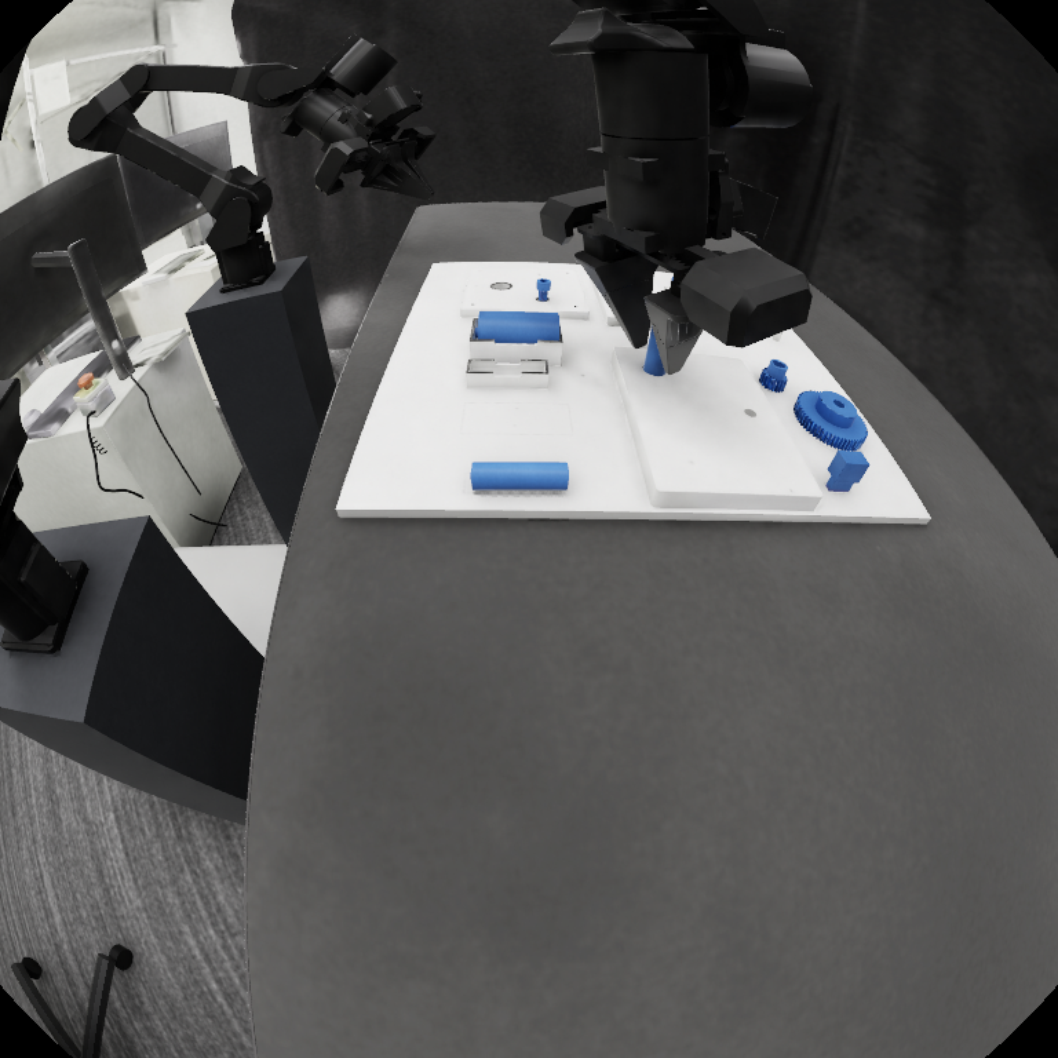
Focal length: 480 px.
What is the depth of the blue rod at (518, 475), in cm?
24.5
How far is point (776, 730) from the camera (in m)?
0.176
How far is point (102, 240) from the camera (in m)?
0.704
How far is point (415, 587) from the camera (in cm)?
21.9
